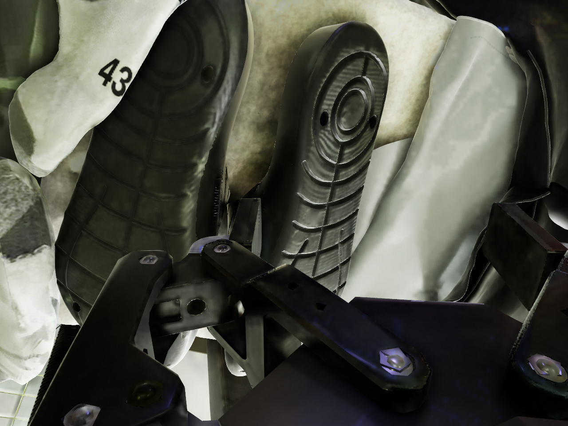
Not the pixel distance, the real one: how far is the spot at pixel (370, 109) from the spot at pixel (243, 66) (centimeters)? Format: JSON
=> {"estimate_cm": 10.3}
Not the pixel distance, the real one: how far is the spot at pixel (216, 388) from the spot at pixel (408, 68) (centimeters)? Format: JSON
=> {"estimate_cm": 117.6}
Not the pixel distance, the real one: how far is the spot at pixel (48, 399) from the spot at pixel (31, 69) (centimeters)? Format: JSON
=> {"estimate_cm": 25.6}
